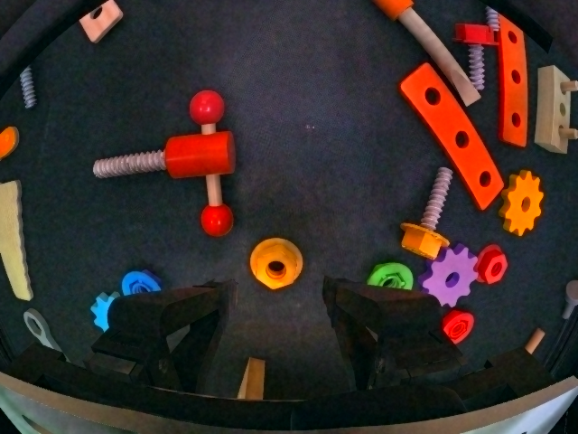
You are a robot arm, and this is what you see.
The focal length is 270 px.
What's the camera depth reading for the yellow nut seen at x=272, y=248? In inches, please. 6.5
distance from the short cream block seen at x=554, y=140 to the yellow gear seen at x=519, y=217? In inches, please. 2.8
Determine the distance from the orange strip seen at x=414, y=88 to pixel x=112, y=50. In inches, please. 8.1
